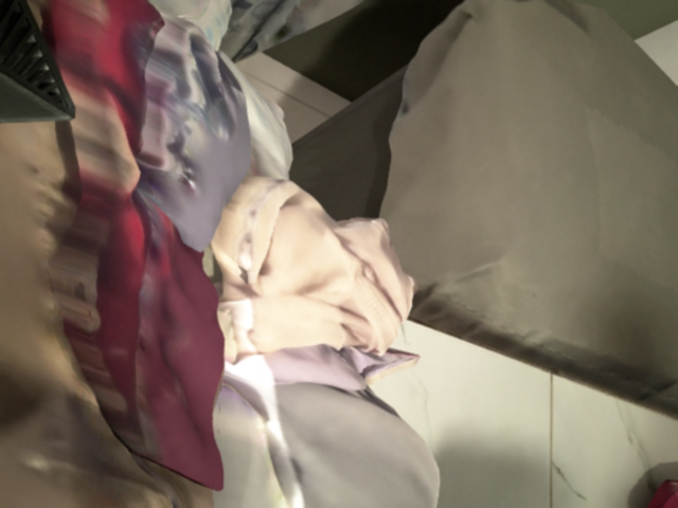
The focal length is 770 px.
The range from the camera to the point at (586, 88) is 127.8 cm.
Of the cream garment located at (290, 262) and the point at (486, 32), the one in front from the camera's view is the cream garment located at (290, 262).
The depth at the point at (83, 12) is 29.5 cm.
Looking through the camera, the point at (462, 120) is about 115.8 cm away.
The distance between the lens and the point at (38, 108) is 16.4 cm.
